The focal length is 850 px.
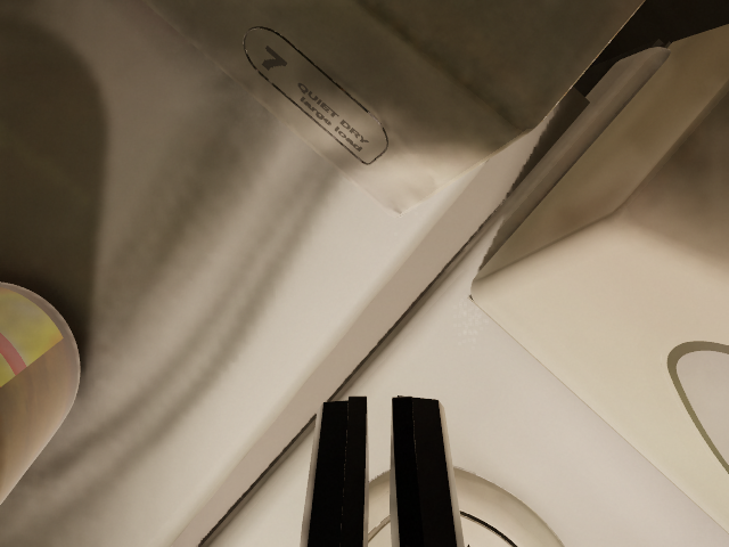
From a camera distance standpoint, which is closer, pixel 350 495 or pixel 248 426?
pixel 350 495

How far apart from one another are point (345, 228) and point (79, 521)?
152mm

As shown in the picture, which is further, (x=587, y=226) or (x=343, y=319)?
(x=343, y=319)

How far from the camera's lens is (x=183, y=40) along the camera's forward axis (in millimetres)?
314

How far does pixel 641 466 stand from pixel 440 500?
0.27 m

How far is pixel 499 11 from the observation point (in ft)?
0.81

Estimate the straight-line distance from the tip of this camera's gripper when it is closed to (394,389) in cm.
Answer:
21.1

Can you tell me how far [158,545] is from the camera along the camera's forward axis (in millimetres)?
330

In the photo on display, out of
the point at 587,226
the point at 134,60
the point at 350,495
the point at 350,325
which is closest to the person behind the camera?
the point at 350,495

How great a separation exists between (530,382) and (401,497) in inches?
9.71

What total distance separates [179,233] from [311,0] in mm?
107

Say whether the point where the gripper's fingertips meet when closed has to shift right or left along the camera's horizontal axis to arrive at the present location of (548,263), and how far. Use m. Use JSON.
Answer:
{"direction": "right", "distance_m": 0.060}

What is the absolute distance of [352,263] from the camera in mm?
329

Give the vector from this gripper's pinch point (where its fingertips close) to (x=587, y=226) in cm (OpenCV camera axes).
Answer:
(6.8, -4.1, 14.7)

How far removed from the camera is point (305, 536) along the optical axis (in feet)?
0.31

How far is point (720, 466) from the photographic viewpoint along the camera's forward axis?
0.31m

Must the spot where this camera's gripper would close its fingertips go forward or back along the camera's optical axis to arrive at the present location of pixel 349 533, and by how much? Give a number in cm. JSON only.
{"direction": "back", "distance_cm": 2.8}

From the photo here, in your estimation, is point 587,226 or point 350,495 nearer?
point 350,495

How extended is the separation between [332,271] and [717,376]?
142 millimetres

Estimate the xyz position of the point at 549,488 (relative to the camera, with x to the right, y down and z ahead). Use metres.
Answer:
(0.075, 0.086, 0.341)

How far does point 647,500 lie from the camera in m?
0.35

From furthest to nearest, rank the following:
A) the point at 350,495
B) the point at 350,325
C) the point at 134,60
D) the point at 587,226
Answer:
the point at 350,325, the point at 134,60, the point at 587,226, the point at 350,495

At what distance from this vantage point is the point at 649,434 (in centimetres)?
32.4

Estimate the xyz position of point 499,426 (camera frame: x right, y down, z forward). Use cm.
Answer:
(5.4, 6.1, 33.6)

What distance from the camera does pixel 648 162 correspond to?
264mm

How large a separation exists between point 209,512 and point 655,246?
0.20 meters

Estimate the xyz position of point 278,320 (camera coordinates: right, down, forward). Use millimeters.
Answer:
(-33, 18, 327)
